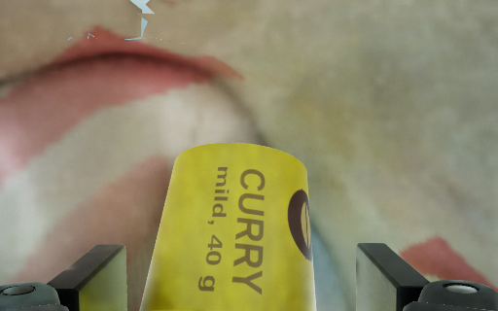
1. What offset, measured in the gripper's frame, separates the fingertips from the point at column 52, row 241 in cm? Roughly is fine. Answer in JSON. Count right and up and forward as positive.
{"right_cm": -5, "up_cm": 1, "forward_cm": 2}
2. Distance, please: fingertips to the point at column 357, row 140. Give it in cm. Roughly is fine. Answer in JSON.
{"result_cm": 5}
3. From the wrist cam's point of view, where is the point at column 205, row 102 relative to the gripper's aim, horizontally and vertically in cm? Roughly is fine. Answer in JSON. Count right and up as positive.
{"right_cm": -1, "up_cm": 5}
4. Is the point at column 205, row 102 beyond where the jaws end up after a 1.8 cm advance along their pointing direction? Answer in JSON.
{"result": true}
